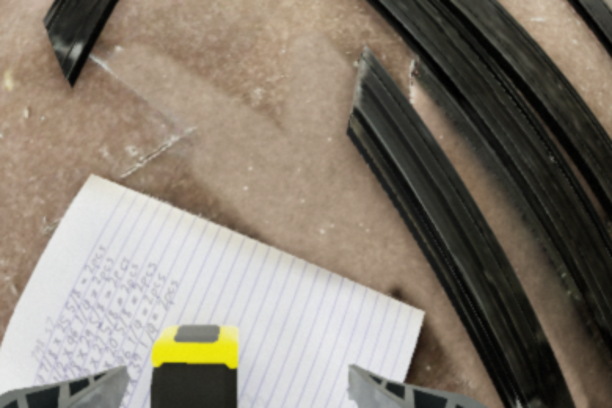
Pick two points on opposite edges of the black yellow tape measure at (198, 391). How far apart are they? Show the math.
True size ≈ 3.6 cm
Opposite edges: (151, 391), (238, 391)
Apparent size = 238 − 151 = 87 px
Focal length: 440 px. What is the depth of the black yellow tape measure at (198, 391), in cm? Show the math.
Depth = focal length × true size / apparent size = 440 × 3.6 / 87 = 18.2 cm
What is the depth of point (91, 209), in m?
0.235
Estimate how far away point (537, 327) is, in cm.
22.5
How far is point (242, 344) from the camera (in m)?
0.220
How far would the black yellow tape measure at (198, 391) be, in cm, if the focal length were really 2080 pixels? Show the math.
Depth = focal length × true size / apparent size = 2080 × 3.6 / 87 = 86.1 cm
